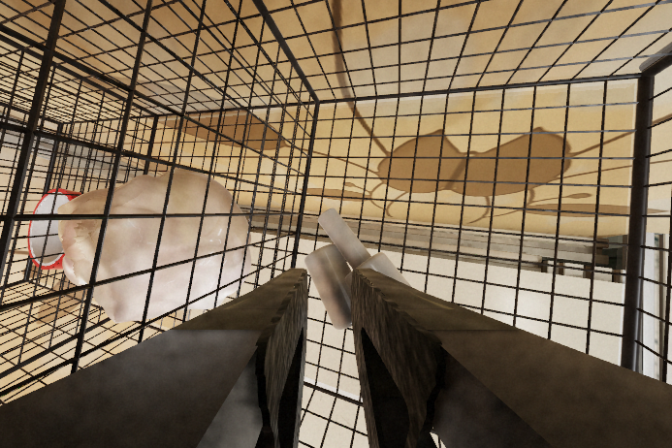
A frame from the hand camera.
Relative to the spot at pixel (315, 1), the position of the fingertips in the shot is lower.
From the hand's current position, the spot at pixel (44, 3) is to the left.
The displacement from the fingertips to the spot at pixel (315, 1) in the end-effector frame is 0.4 centimetres to the left, 8.0 centimetres up and 2.0 centimetres forward.
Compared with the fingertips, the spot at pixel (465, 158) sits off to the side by 5.5 centimetres to the right.
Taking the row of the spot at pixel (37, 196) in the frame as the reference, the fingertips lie below it.
